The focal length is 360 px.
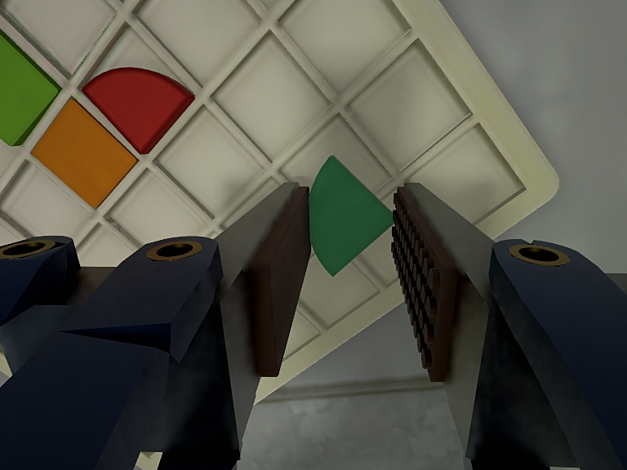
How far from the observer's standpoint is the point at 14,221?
13.9cm

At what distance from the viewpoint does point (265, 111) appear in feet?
0.37

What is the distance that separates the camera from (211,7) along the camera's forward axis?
0.10 metres

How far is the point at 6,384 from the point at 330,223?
0.271 feet

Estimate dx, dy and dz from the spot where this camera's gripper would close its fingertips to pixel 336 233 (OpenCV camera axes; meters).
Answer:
(-0.004, 0.003, 0.001)

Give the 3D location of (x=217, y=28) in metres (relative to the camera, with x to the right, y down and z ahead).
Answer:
(-0.027, -0.060, 0.106)

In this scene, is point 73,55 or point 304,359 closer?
point 73,55

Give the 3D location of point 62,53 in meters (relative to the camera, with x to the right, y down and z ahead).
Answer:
(-0.076, -0.056, 0.114)

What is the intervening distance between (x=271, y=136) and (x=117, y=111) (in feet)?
0.15

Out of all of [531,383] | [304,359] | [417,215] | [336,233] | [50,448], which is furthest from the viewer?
[304,359]

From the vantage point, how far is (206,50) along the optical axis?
0.11 meters

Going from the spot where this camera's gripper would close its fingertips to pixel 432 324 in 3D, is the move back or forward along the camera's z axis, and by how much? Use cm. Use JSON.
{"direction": "back", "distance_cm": 4.6}

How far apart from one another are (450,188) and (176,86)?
0.09m

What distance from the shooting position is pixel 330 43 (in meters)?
0.10

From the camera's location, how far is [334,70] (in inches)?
4.15

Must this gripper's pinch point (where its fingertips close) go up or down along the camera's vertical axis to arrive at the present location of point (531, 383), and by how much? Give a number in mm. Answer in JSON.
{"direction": "down", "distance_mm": 20}

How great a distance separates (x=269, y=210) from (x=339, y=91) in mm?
53

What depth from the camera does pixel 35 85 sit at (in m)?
0.12

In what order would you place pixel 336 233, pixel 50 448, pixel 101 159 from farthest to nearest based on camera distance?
pixel 101 159 → pixel 336 233 → pixel 50 448

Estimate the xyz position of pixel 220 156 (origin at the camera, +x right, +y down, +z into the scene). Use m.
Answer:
(-0.030, -0.026, 0.120)

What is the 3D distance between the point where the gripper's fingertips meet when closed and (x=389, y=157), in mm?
28

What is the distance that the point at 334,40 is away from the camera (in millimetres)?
103

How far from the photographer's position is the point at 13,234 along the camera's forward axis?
138mm

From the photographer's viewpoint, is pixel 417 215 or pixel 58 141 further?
pixel 58 141

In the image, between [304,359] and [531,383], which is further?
[304,359]

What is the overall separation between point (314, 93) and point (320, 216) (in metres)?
0.04
